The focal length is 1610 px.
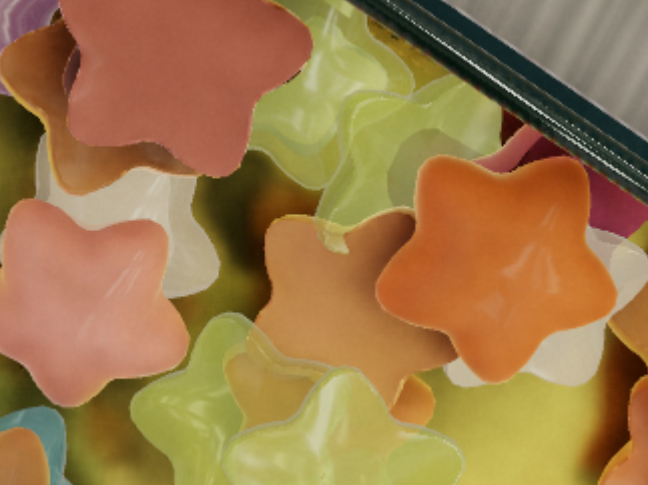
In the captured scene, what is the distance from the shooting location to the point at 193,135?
0.128m

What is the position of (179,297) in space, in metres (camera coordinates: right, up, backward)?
(-0.014, -0.005, -0.150)

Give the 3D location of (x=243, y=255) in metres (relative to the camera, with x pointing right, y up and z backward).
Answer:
(-0.007, -0.001, -0.150)

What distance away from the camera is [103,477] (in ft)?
0.505

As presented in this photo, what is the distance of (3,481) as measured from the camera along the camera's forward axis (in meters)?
0.135

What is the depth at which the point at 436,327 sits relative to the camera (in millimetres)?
135

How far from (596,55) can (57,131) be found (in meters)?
0.050

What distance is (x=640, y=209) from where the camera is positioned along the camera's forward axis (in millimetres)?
144

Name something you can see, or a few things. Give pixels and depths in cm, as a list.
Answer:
- orange jelly star (470,271): 13.2 cm

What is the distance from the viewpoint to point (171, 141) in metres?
0.127

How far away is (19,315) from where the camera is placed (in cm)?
13.9

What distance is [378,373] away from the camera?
0.143 m
